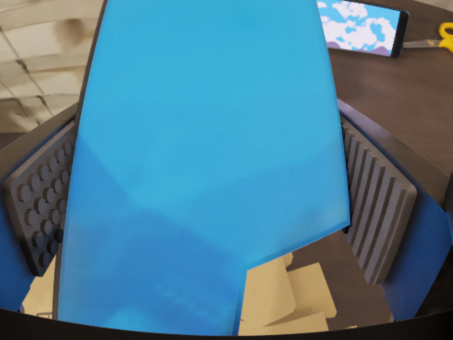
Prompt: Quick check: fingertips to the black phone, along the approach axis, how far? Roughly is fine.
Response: Approx. 13 in

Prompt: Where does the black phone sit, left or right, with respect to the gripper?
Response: Right

